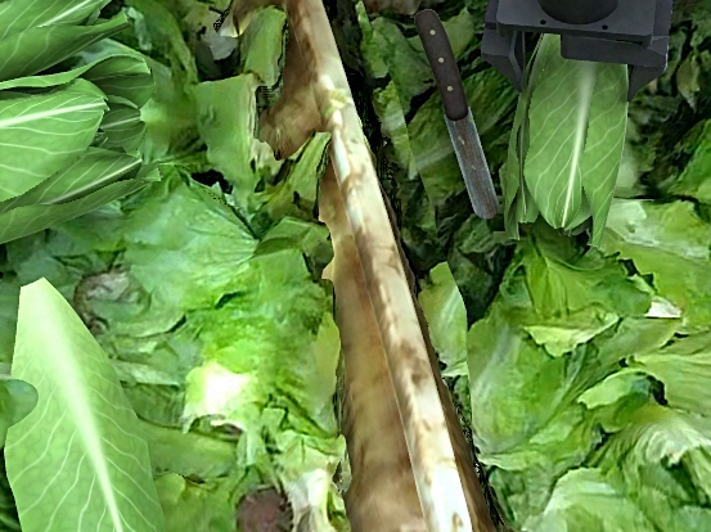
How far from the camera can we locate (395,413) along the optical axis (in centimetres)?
54.4

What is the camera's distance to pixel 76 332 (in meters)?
0.560

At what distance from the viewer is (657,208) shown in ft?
2.326

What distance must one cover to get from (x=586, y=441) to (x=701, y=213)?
20.5cm

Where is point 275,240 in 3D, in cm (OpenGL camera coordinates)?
(-4.5, 1.4, -58.1)

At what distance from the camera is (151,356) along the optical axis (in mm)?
604

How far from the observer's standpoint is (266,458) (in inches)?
23.06

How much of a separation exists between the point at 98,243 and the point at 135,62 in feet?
0.422

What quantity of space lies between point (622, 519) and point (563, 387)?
0.351 feet

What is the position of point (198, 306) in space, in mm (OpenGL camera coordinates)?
(-94, -26, -605)

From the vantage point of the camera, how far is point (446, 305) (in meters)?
0.544

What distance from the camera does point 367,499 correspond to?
0.549 metres

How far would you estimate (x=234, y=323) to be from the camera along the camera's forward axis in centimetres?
60.1

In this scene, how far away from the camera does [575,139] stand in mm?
658

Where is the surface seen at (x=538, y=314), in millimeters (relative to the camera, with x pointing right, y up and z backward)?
(137, -36, -684)
